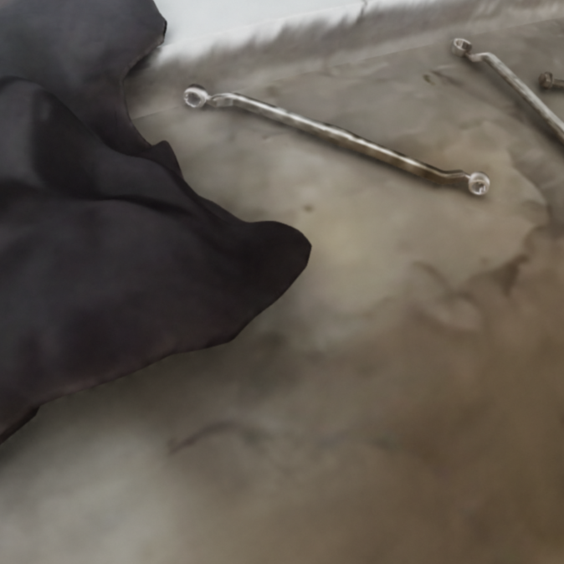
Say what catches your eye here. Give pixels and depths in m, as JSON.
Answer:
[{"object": "silver double ring spanner", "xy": [347, 141], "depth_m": 0.260}, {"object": "dark cloth rag", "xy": [70, 243], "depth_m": 0.139}]

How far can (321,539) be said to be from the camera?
0.586 ft

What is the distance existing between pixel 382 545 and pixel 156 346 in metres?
0.114

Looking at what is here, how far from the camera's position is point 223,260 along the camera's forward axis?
0.151m

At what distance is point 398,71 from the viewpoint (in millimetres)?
302

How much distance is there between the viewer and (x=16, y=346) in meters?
0.123

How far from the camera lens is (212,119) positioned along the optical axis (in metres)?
0.267

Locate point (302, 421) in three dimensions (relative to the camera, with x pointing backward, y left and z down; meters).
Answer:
(-0.200, -0.009, 0.053)

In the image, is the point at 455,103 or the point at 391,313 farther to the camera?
the point at 455,103

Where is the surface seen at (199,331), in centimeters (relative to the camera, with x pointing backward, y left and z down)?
(-14.0, 2.2, 1.3)

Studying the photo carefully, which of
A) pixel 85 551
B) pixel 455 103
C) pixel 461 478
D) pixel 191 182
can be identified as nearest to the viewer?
pixel 85 551

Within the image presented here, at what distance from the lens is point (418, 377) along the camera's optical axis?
0.213 meters

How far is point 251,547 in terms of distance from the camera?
0.573ft

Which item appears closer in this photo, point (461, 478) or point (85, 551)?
point (85, 551)

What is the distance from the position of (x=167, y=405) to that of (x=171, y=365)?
16mm

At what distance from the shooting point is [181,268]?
0.140 metres

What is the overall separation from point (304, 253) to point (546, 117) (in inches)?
8.47

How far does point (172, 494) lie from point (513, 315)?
0.163 meters
